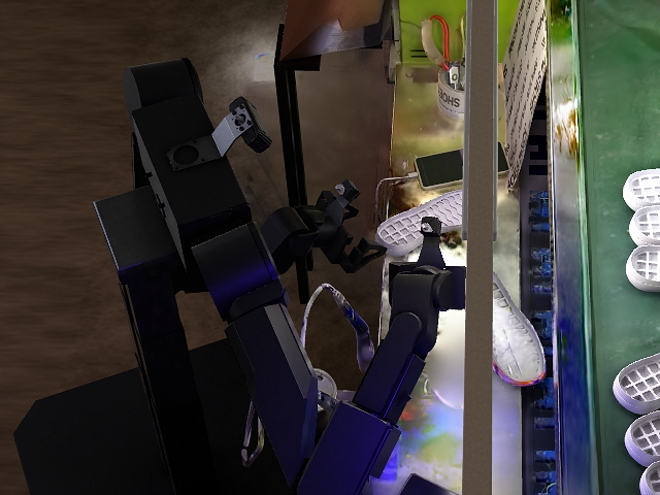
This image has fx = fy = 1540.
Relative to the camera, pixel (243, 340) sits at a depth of 222 cm.
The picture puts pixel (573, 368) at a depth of 213 cm.
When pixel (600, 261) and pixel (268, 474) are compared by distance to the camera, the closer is pixel (600, 261).
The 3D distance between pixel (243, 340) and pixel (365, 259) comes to 47 cm.
